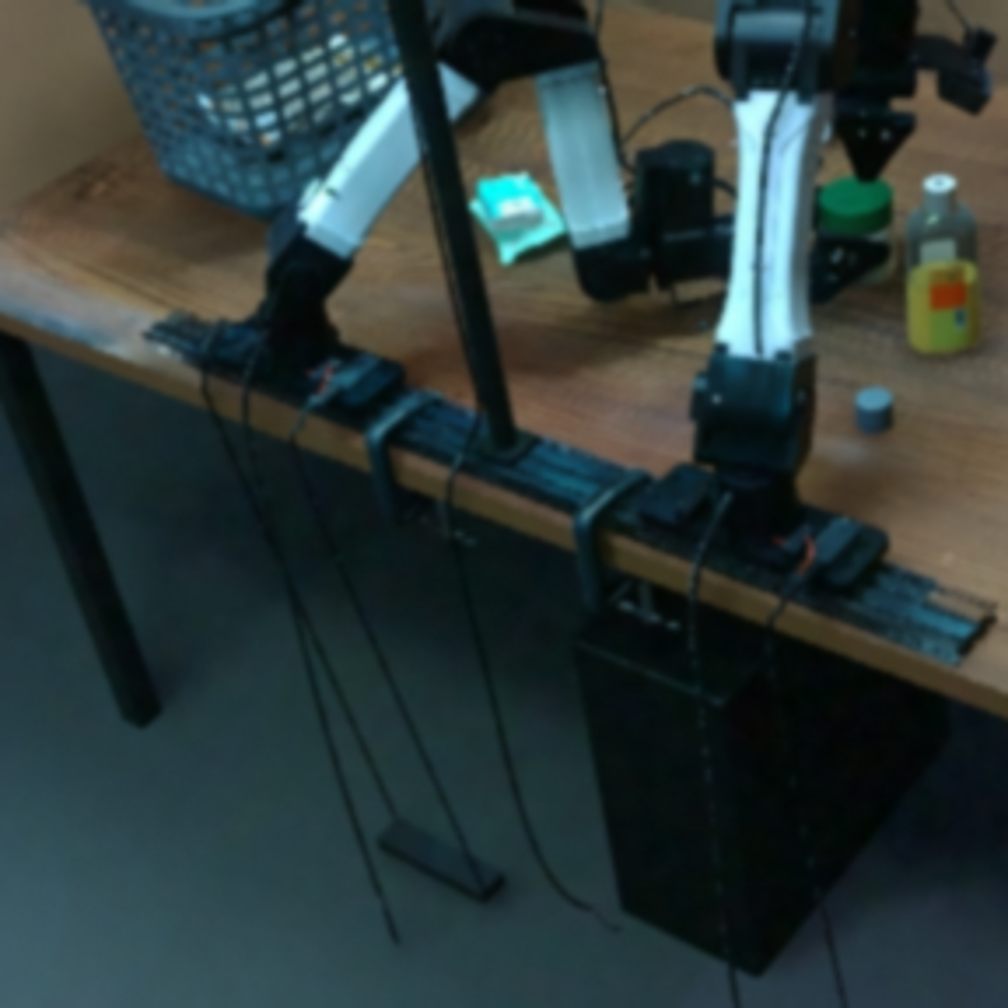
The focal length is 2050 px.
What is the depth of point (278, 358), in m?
1.85
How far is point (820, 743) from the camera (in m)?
2.16
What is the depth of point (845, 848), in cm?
229.6
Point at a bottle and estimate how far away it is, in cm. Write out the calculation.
Pixel: (957, 274)
Opposite edges: (906, 264), (975, 264)
Size in pixels = 975 - 906 = 69 px
True size ~ 5.8 cm
Distance = focal length * true size / size in pixels = 2050 * 5.8 / 69 = 172.3 cm
